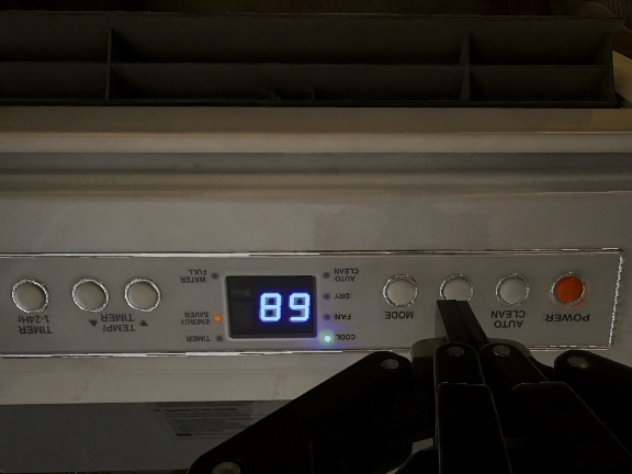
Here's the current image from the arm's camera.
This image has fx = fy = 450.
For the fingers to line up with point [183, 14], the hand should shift 0.13 m to the left.
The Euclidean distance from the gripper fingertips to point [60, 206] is 0.17 m.
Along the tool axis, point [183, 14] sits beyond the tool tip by 0.10 m.
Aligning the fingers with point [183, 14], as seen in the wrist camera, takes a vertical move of 0.13 m up.
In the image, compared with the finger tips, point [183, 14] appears higher.
